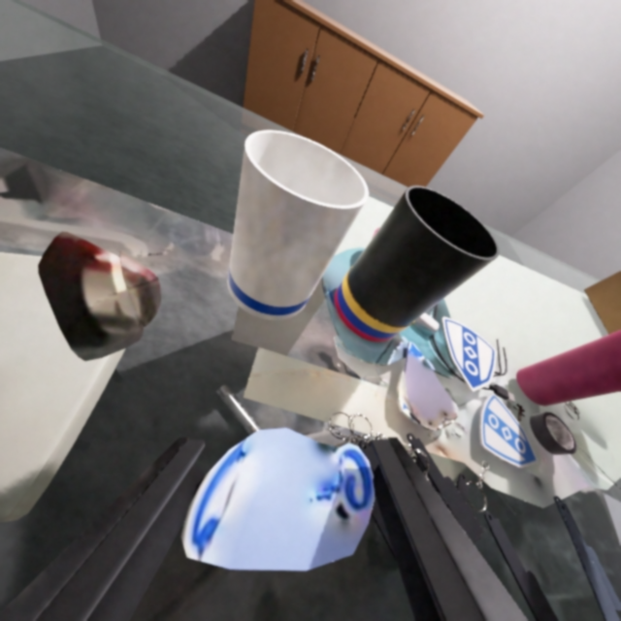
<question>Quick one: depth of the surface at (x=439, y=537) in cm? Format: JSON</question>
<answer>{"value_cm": 6.5}</answer>
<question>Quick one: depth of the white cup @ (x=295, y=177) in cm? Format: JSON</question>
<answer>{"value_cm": 24.1}</answer>
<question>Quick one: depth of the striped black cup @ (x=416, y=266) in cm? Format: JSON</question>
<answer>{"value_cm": 21.4}</answer>
